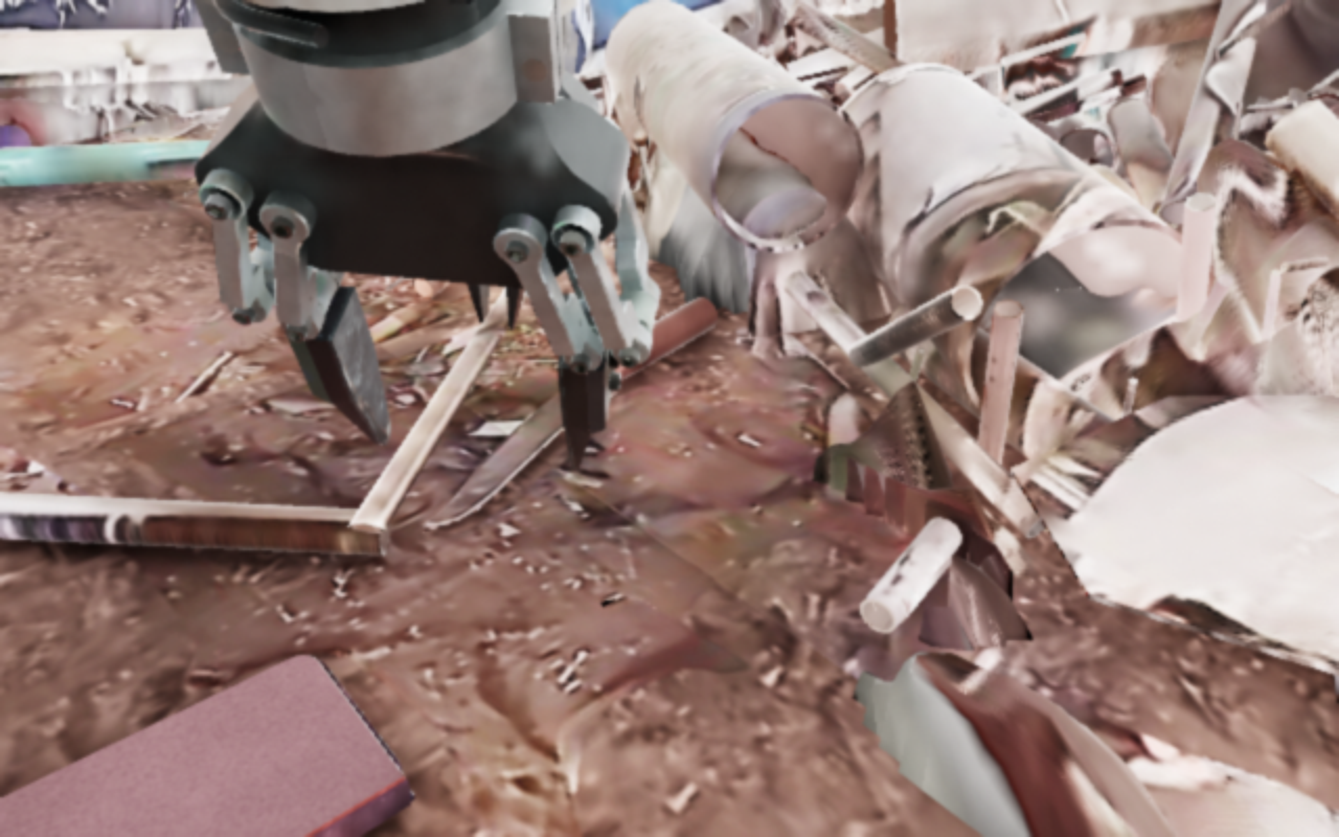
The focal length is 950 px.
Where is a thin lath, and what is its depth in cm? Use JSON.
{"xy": [461, 381], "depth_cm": 43.5}
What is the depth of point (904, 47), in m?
0.739
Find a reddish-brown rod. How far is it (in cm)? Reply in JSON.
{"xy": [30, 513], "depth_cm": 44.4}
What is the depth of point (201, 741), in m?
0.352
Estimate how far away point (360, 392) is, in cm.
27.8
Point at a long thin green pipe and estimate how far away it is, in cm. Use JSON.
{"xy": [101, 164], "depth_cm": 78.9}
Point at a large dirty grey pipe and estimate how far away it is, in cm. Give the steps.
Position in the image: (714, 93)
Opposite edges: (679, 171), (781, 69)
Size in pixels = √((781 − 679)² + (171 − 69)²) = 144 px
Physical size ≈ 9.1 cm
Distance = focal length × physical size ÷ size in pixels = 950 × 9.1 ÷ 144 = 60.0 cm
